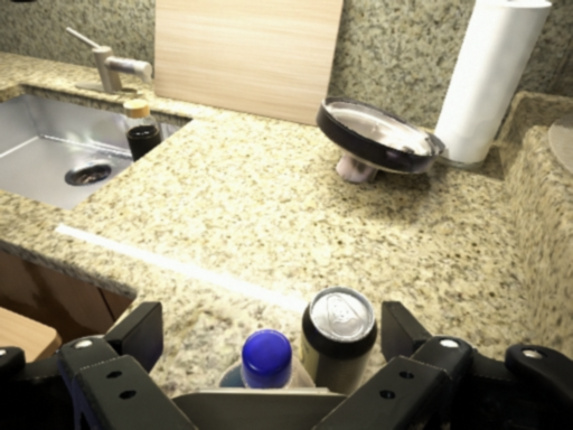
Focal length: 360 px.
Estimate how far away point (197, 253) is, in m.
0.518
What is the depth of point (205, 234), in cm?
54.9
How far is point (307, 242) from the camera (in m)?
0.542
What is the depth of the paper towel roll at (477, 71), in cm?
60.8
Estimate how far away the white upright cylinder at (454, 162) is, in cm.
68.7
